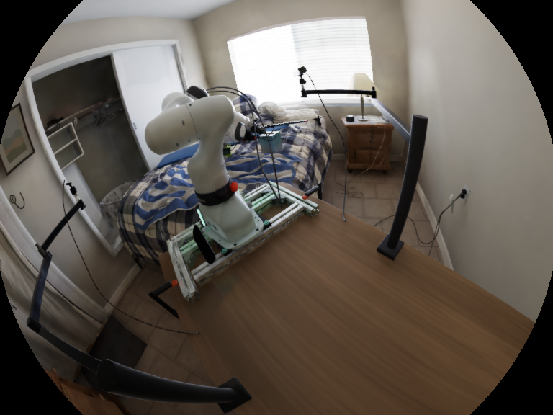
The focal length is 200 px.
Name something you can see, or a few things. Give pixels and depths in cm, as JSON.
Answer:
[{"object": "blue striped towel", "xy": [158, 204], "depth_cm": 101.7}]

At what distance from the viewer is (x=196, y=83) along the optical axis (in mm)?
2103

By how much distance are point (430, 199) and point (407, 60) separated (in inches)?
62.89

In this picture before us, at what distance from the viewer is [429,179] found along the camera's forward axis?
1.426m

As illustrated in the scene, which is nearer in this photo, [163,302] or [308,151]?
[163,302]

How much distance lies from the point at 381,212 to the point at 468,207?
84.6 cm

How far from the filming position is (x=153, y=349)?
93.1cm

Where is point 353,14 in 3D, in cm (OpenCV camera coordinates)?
(87.6, -218.9, 130.4)

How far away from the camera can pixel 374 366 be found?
260 millimetres

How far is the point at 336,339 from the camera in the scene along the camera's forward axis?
0.329 meters

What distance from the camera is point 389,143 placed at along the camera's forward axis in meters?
1.799

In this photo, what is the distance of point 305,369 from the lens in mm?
291

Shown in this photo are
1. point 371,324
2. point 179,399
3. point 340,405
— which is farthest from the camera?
point 371,324

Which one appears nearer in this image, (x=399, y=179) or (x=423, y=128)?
(x=423, y=128)

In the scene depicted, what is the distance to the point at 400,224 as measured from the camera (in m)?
0.404

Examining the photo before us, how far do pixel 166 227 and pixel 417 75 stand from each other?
2.567 meters

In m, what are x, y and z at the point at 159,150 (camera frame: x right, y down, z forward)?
(-0.287, -0.138, 0.406)

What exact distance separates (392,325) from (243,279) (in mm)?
389
